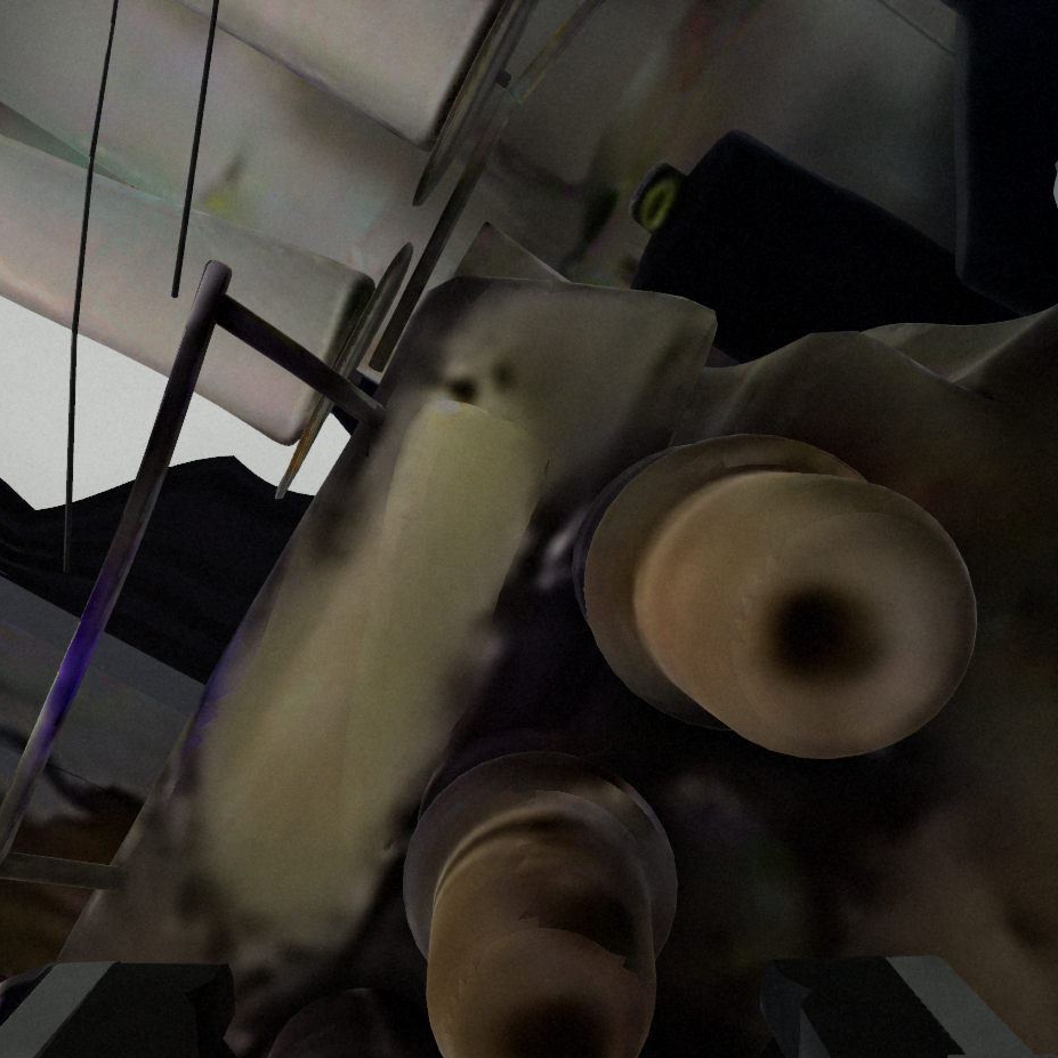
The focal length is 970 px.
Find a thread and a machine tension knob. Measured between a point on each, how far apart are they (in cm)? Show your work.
Thread: pixel (97, 122), depth ≈ 14.8 cm
Machine tension knob: pixel (535, 1012), depth ≈ 7.4 cm
Offset across the image ≈ 12.1 cm
Depth offset = 14.8 - 7.4 = 7.4 cm
Distance = sqrt(offset across the image^2 + depth offset^2) = sqrt(12.1^2 + 7.4^2) = 14.2 cm
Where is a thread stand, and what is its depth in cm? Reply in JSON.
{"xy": [442, 233], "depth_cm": 44.1}
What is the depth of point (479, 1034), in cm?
7.5
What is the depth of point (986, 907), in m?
0.108
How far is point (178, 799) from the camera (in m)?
0.127
